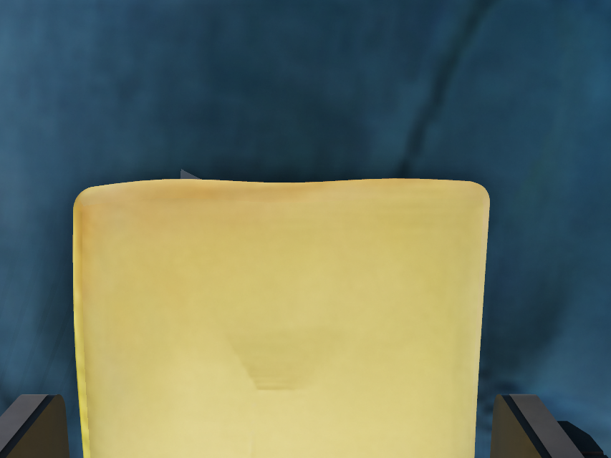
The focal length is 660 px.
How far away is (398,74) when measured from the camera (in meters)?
0.13

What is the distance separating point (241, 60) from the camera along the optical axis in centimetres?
13.0

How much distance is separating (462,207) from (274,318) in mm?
34

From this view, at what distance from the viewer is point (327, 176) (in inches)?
5.31

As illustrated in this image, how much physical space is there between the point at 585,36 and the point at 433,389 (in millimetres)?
76

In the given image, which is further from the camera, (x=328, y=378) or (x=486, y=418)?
(x=486, y=418)

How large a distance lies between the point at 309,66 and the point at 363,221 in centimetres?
4.3

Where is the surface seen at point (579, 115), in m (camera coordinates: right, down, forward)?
(0.055, -0.023, 0.133)

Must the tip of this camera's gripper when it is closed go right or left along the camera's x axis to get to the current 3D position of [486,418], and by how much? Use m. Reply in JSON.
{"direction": "right", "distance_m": 0.045}

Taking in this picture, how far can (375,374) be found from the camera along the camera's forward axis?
0.350 ft

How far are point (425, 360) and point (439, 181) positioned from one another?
1.14 inches

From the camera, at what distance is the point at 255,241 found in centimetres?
10.2

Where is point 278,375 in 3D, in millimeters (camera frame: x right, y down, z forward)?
(-4, 24, 106)

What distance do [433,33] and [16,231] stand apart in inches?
3.70

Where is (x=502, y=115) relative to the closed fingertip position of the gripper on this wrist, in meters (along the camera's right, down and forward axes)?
(0.045, -0.062, 0.000)

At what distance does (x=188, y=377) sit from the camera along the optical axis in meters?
0.11

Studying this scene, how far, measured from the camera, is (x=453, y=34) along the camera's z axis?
0.13 metres

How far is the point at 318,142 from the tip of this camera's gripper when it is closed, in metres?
0.06

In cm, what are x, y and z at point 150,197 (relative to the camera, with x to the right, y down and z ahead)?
(-2.4, -0.5, 10.2)

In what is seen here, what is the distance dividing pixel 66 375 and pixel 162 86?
0.216 ft

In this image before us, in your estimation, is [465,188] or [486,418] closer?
[465,188]

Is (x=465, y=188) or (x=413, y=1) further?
(x=413, y=1)

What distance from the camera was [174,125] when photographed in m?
0.13

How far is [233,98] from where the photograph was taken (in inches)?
5.17
